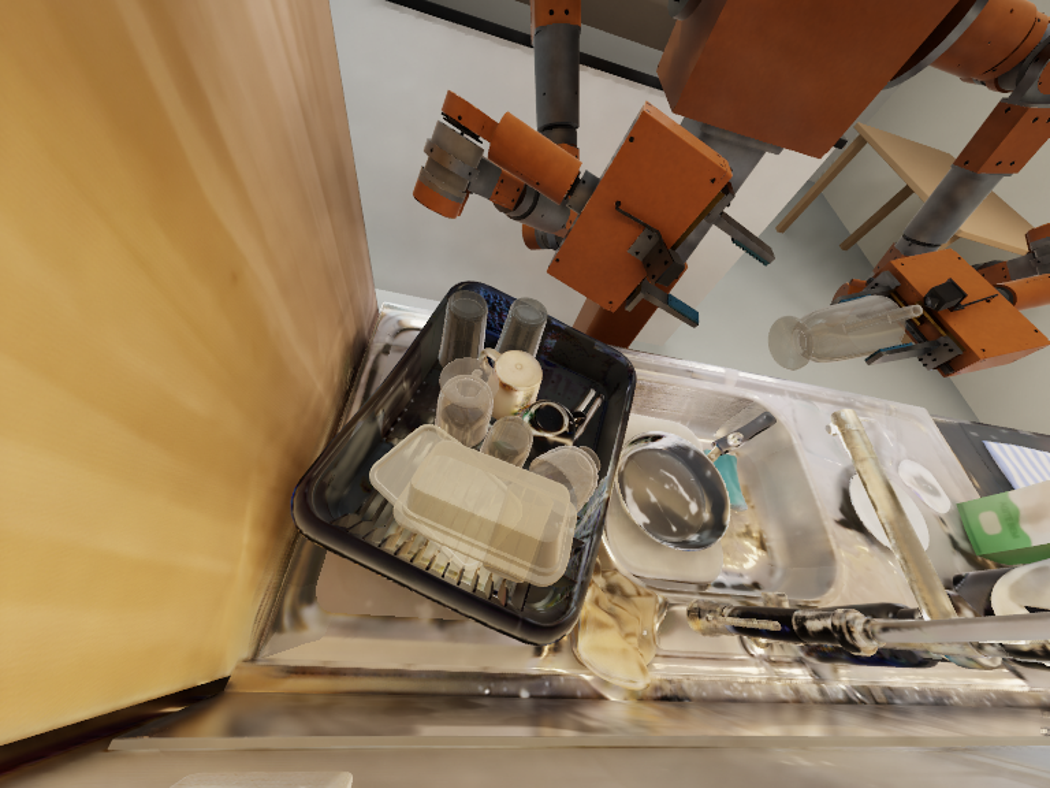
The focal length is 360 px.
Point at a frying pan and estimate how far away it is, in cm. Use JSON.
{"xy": [654, 469], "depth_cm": 65.6}
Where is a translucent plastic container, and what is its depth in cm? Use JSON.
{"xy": [505, 517], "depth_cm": 35.0}
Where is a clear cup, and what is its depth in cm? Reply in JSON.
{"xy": [473, 400], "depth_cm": 40.9}
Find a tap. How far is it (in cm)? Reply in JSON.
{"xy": [941, 621], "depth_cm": 19.7}
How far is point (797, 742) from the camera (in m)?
0.292
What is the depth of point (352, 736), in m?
0.235
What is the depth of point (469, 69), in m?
1.026
